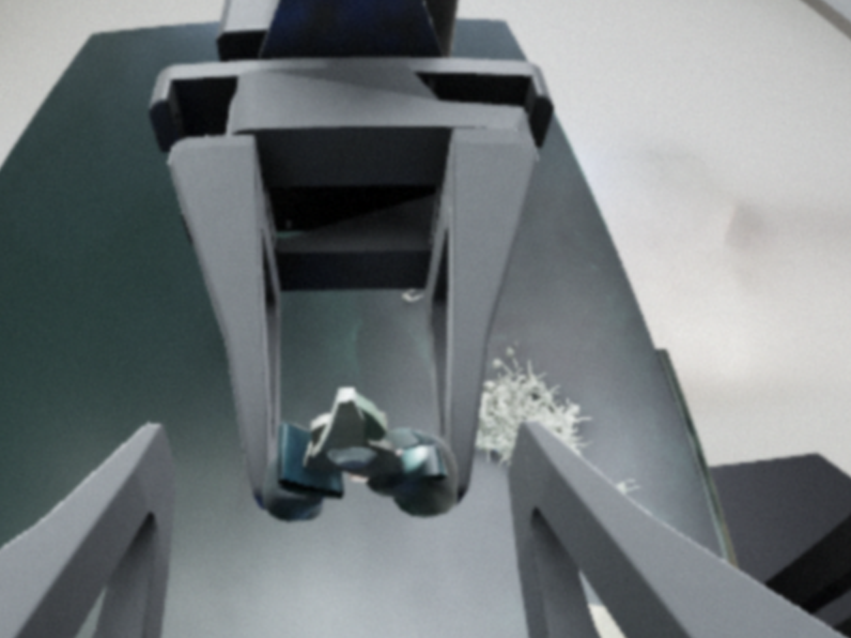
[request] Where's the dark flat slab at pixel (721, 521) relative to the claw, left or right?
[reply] Right
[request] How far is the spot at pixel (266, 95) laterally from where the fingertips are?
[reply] 0.017 m to the left
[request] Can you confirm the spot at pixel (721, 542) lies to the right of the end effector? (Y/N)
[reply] Y
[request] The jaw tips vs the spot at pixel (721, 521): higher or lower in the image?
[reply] Higher
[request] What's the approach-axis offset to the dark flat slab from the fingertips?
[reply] 0.135 m
